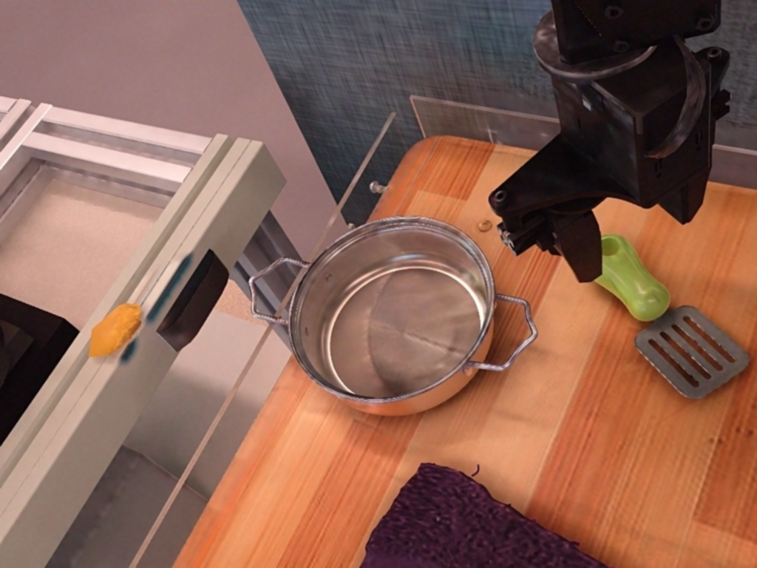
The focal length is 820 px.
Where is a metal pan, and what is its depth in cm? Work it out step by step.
Pixel: (422, 316)
Edges: (297, 362), (490, 265)
Size in pixels = √((490 − 297)² + (362 − 265)²) = 216 px
True size ≈ 9.8 cm
Depth = focal length × true size / size in pixels = 820 × 9.8 / 216 = 37.2 cm
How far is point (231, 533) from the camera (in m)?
0.37
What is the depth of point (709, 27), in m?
0.23
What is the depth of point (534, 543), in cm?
31.2
